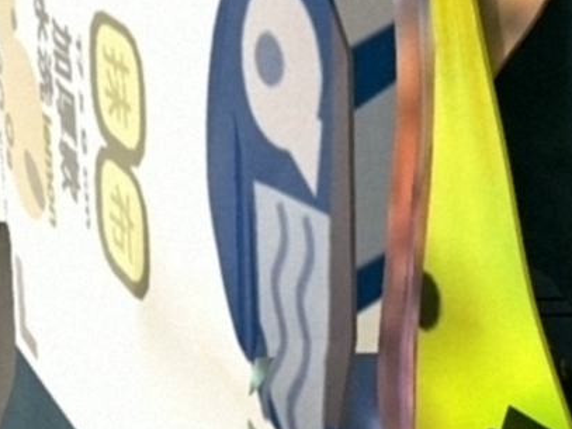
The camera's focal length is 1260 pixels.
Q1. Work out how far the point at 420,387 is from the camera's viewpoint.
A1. 118 millimeters

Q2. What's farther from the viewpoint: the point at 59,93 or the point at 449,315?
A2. The point at 59,93

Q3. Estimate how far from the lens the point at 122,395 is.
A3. 181 millimeters

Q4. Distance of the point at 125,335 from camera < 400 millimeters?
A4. Yes

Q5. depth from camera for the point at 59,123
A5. 189 millimeters

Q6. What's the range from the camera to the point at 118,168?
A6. 168 millimeters

